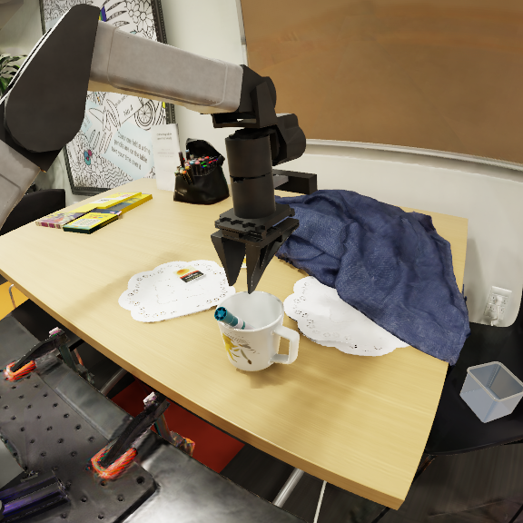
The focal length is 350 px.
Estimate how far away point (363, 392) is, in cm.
42.1
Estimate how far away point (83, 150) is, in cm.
209.6
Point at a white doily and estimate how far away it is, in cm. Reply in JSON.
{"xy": [361, 334], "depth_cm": 52.3}
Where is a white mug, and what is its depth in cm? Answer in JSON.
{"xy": [252, 308], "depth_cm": 52.7}
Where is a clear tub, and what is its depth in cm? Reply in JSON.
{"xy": [487, 400], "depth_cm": 56.8}
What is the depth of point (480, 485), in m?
0.76
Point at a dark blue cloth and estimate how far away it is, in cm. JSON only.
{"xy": [344, 225], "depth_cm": 69.8}
